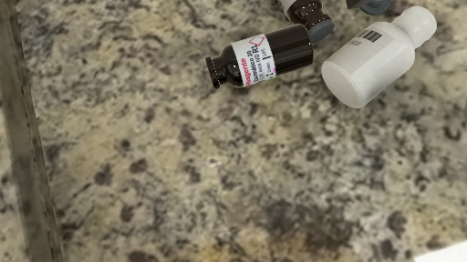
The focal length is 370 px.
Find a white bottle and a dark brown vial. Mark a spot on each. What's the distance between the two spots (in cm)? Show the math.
White bottle: at (383, 46), depth ≈ 18.6 cm
Dark brown vial: at (235, 65), depth ≈ 19.8 cm
Offset across the image ≈ 7.6 cm
Depth offset = 19.8 − 18.6 = 1.2 cm
Distance = √(offset across the image² + depth offset²) = √(7.6² + 1.2²) = 7.7 cm
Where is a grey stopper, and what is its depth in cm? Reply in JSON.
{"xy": [326, 26], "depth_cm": 20.7}
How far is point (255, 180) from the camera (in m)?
0.209
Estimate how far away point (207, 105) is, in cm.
22.0
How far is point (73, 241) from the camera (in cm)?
20.8
